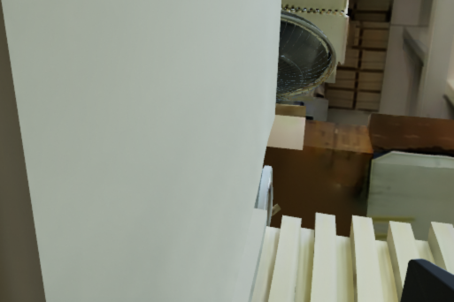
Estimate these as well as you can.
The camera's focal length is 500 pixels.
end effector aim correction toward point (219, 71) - 1.8 cm to the right, 1.9 cm up
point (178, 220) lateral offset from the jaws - 0.3 cm to the right
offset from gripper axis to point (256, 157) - 5.8 cm to the right, 8.3 cm down
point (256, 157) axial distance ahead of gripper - 19.1 cm
